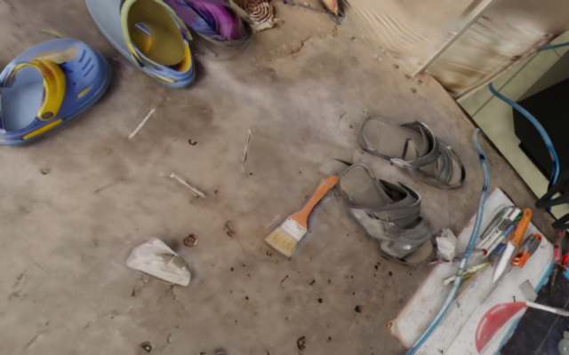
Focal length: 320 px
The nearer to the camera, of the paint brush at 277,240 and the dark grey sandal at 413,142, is the paint brush.
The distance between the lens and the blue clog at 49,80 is 48.5 centimeters.
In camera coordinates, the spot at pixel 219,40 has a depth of 57.5 centimeters.
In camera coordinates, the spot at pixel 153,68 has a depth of 56.5 centimeters.
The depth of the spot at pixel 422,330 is 60.3 centimeters.
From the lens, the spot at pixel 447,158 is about 64.6 centimeters away.
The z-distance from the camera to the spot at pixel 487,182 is 63.4 centimeters.
